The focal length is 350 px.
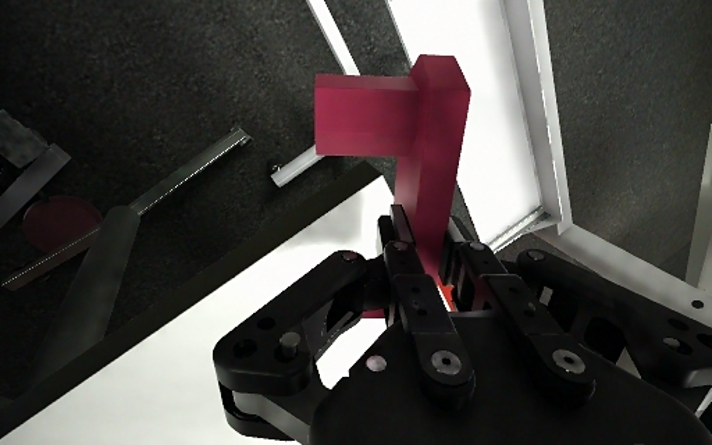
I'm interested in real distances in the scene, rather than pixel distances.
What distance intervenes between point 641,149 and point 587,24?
2.398 ft

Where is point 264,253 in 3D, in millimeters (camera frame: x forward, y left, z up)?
(207, 55, -19)

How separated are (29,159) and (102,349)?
27.33 inches

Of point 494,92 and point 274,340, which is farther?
point 494,92

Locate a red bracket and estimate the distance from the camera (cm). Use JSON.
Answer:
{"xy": [374, 116], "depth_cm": 13.4}

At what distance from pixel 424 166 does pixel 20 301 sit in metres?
1.16

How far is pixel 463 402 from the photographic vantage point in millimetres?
71

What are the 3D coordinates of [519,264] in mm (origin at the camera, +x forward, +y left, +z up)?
(123, -58, -15)

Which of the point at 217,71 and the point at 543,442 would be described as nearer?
the point at 543,442

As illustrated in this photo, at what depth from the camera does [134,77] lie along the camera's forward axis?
0.74m

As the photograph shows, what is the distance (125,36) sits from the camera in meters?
0.71

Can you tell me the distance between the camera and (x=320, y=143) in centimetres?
14.1

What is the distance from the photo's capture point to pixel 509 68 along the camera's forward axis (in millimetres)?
273

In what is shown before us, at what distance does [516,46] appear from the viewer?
0.848 ft

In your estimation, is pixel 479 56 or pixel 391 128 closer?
pixel 391 128

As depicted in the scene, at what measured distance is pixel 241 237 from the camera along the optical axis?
1008 mm

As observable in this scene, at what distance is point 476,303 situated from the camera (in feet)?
0.36

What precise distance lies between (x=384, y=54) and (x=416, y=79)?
0.88 m
